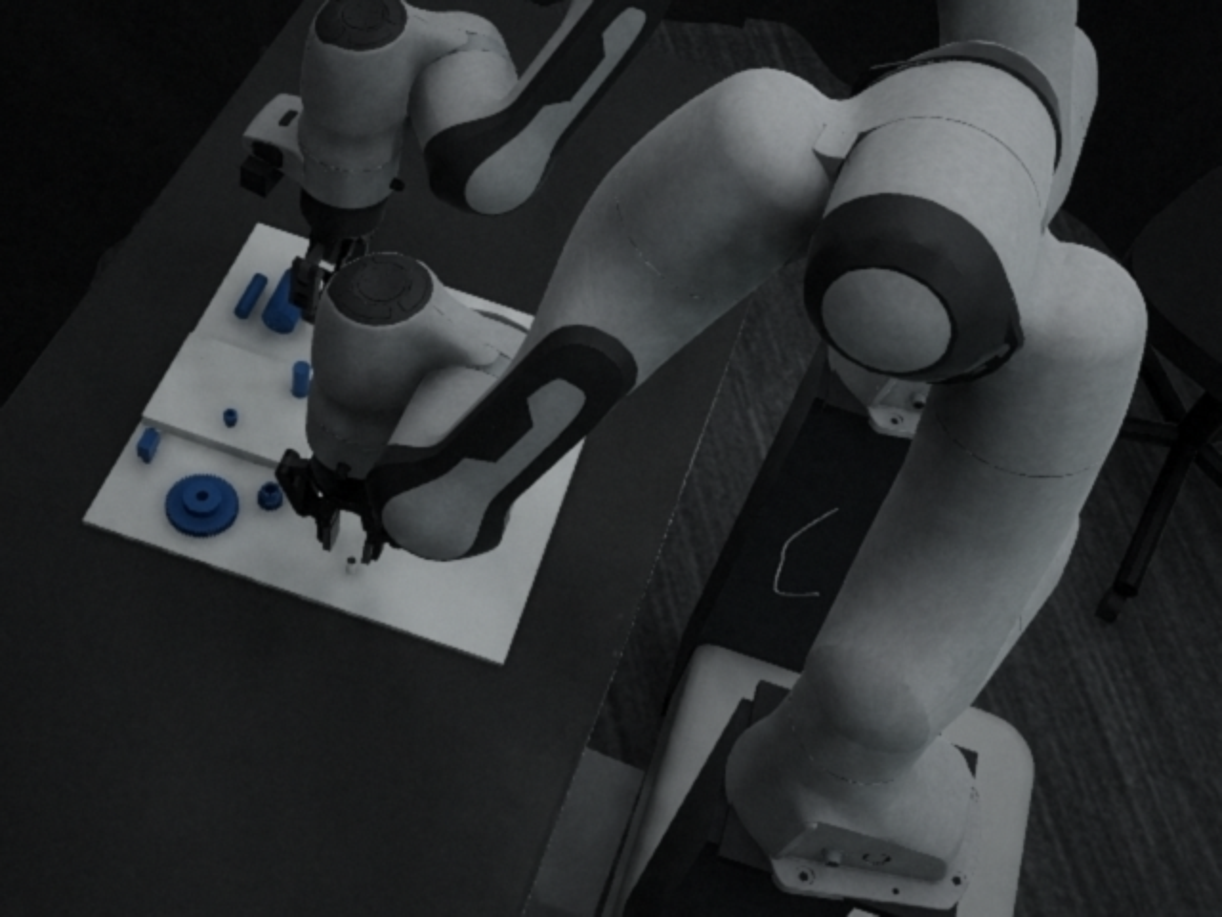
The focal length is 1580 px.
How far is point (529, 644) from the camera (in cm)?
138.7
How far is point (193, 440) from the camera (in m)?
1.431
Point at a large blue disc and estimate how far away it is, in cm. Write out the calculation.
Position in the image: (199, 497)
Edges: (164, 506), (238, 506)
Size in the image = 238 - 164 = 74 px
Physical size ~ 6.3 cm
Distance = focal length * physical size / size in the image = 1580 * 6.3 / 74 = 134.5 cm
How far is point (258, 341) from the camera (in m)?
1.512
